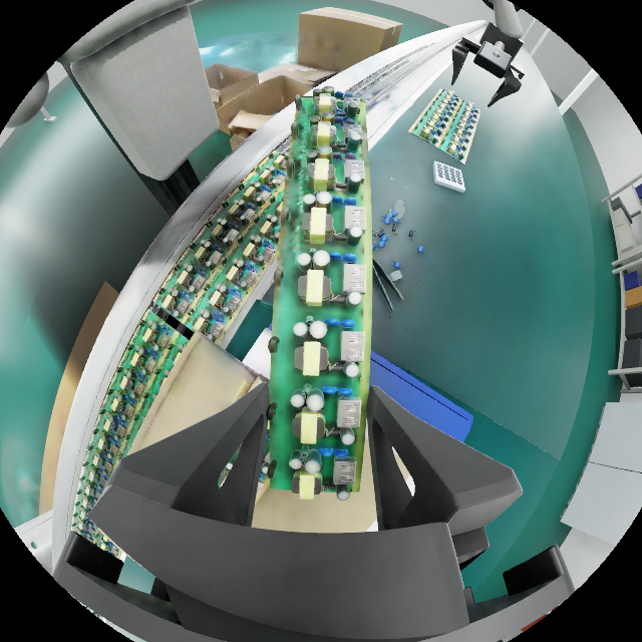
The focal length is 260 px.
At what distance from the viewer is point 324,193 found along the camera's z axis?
0.360ft

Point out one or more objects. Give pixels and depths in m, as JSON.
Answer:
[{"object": "white component tray", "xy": [449, 179], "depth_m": 0.274}, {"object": "green circuit board strip", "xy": [339, 234], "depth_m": 0.116}, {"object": "green circuit board panel", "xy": [461, 122], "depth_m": 0.301}]

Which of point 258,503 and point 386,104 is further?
point 386,104

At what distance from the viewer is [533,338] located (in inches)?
9.92

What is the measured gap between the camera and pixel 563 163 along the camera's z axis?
353 mm

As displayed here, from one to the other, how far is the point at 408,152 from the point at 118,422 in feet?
1.649

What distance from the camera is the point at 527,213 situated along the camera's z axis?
0.291 meters

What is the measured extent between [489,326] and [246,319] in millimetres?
263

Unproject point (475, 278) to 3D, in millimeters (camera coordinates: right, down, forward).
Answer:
(181, -50, 258)

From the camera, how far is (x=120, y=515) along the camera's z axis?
28 millimetres

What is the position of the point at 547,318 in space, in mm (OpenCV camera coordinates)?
(316, -4, 259)

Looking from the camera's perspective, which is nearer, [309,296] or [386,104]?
[309,296]

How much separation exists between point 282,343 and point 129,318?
0.753 ft

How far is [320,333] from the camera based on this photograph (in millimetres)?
105

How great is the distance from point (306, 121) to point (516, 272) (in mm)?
308

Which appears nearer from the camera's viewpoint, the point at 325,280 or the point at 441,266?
the point at 325,280

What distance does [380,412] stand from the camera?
0.293 ft

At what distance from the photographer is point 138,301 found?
23.7 centimetres
